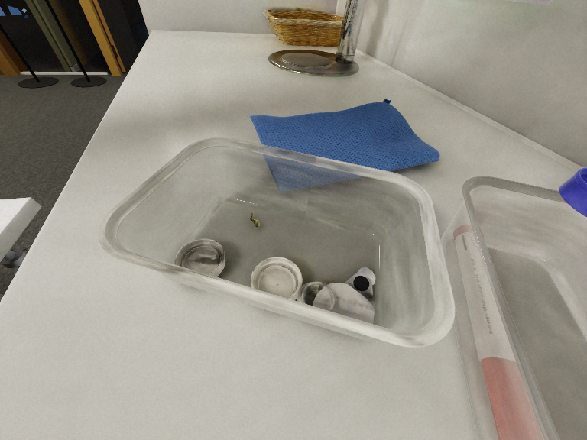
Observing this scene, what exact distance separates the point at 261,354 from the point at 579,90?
18.32 inches

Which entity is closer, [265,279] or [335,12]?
[265,279]

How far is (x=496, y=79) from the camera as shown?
35.9 cm

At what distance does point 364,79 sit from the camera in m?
0.489

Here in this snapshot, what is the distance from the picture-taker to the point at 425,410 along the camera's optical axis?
115mm

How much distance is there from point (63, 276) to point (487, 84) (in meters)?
0.581

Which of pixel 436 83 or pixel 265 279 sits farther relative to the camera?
pixel 436 83

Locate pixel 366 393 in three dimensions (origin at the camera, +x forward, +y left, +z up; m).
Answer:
(0.118, -0.038, -0.090)

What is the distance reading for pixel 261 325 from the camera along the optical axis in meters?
0.137

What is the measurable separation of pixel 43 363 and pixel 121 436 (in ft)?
0.193

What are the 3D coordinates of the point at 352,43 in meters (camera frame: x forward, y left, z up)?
(0.528, -0.138, 0.411)

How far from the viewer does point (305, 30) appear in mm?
625

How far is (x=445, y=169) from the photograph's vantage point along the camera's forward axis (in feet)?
0.885

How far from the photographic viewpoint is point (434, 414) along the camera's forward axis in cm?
11.4

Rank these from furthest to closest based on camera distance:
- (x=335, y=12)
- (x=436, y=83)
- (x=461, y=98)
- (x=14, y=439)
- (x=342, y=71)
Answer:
1. (x=335, y=12)
2. (x=342, y=71)
3. (x=436, y=83)
4. (x=461, y=98)
5. (x=14, y=439)

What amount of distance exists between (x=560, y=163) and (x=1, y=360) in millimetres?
557

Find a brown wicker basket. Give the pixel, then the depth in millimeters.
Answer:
(329, 33), 652 millimeters

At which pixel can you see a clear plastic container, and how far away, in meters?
(319, 228), 0.190 meters

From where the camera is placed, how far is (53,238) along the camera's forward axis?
0.546 ft
